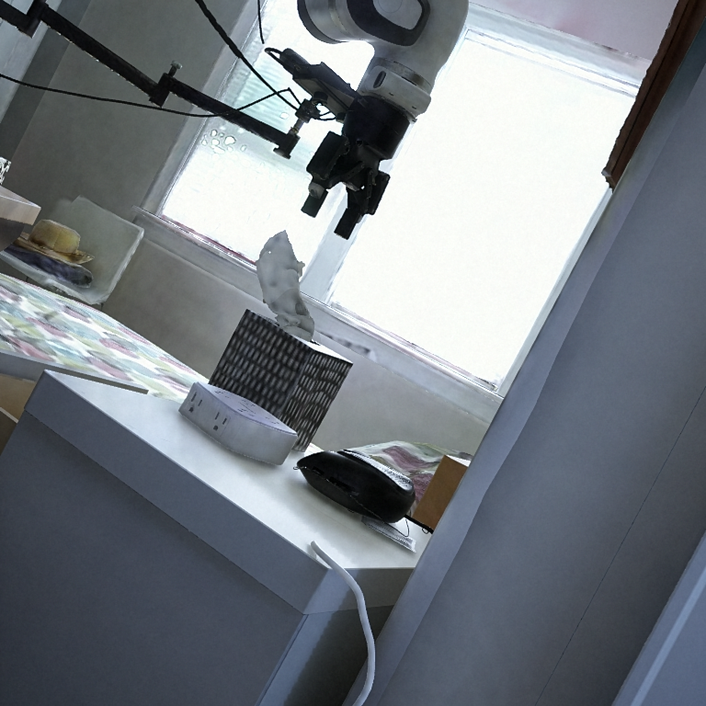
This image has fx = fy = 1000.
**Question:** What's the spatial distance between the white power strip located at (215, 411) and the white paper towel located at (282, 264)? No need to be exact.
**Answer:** About 30 cm

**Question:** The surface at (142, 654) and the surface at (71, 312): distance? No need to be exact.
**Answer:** About 233 cm

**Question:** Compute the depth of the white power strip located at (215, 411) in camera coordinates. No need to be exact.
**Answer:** About 107 cm

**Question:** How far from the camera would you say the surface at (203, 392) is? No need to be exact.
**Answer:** About 109 cm

